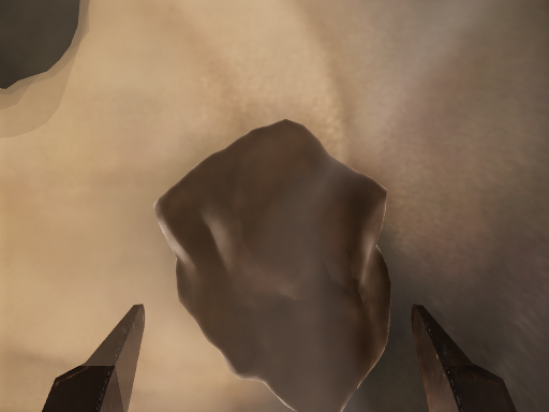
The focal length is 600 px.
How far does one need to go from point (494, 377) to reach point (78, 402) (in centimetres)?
8.9

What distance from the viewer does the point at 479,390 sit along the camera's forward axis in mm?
128

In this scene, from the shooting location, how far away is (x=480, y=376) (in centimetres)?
13.2

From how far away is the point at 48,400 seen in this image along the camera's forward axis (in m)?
0.126

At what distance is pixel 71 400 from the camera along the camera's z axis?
12.6cm

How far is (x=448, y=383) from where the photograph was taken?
0.131 meters

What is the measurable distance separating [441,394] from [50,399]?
8.5 cm

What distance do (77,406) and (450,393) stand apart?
7.8 cm

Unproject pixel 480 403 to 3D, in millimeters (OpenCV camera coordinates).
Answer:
(43, 41, 125)

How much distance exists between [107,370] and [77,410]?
0.47 inches

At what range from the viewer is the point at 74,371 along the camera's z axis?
0.133 meters

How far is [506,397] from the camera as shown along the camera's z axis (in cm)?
12.7

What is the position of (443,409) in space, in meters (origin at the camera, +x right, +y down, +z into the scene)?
(0.038, 0.045, 0.135)

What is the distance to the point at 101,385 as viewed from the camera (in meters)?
0.129

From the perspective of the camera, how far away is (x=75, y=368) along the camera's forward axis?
0.134 metres

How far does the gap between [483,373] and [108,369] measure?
8.3cm

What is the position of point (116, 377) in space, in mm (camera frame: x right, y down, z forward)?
(-36, 39, 136)
